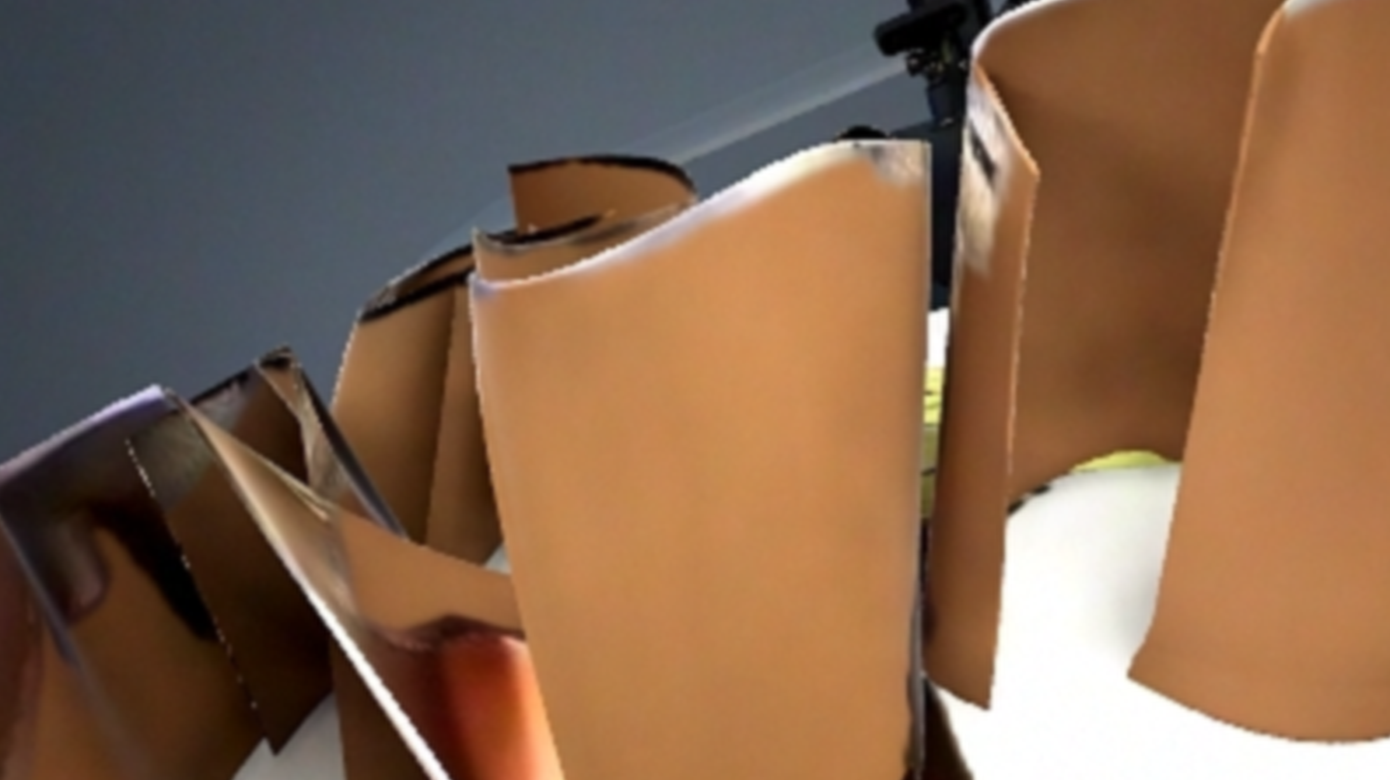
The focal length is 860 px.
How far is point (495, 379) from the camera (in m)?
0.401
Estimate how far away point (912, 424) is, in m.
0.515
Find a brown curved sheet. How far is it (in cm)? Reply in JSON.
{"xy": [687, 498], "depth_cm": 39.2}
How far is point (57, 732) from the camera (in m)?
0.515
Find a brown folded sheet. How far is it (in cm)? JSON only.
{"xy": [386, 645], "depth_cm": 54.1}
